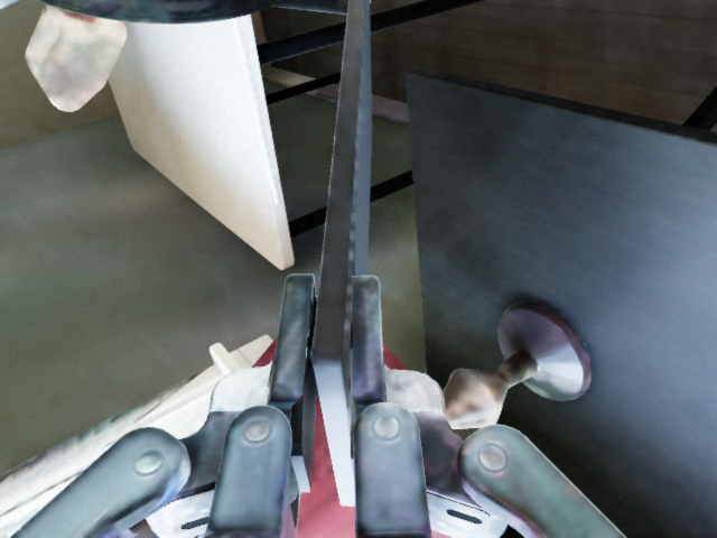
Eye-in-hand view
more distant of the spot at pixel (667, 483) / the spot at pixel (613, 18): the spot at pixel (613, 18)
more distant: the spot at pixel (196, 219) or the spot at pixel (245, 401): the spot at pixel (196, 219)
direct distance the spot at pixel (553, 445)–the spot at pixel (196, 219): 0.86m
